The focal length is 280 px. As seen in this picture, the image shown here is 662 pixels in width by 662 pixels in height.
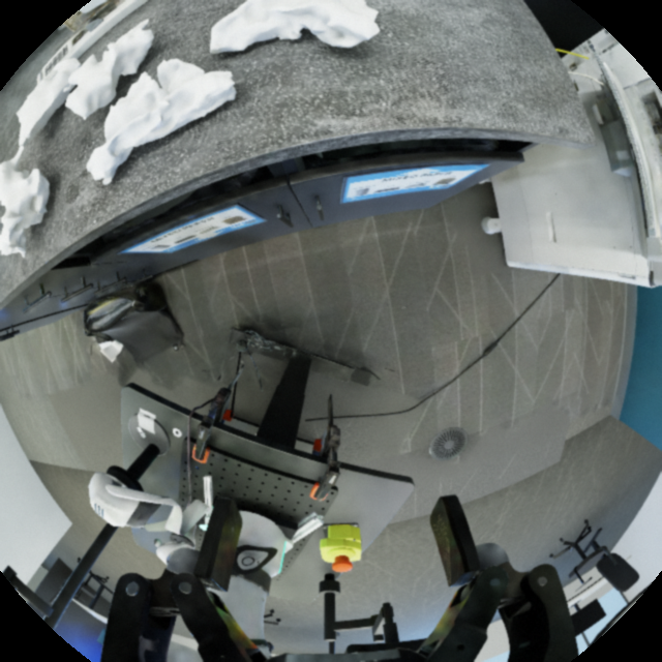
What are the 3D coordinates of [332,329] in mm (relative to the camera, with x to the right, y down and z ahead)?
(6, -6, 1168)

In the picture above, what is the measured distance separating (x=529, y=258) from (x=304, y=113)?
102.7 cm

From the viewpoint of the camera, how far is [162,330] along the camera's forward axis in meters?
1.142

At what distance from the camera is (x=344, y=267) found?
3.637 ft

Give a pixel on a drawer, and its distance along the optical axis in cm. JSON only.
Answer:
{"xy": [82, 275], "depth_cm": 49.0}

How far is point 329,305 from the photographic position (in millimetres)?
1145

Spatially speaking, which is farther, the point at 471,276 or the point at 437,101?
the point at 471,276

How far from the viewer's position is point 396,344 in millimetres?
1187

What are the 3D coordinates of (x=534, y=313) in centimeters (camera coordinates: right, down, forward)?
(102.2, -8.6, 115.8)

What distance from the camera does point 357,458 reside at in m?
1.329

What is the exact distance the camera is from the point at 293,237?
42.45 inches

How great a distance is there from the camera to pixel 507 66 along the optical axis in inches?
7.76

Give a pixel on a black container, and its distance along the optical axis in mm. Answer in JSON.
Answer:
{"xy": [127, 306], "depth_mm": 903}

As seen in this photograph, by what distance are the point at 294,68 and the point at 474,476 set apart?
1892 mm

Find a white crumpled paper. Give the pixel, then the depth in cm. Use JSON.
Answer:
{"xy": [183, 98], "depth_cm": 18.3}

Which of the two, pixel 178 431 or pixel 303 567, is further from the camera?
pixel 303 567

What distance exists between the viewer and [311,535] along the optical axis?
19.56 inches

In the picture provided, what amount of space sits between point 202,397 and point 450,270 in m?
1.288

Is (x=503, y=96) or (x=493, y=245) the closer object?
(x=503, y=96)

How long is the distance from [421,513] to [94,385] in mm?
2178
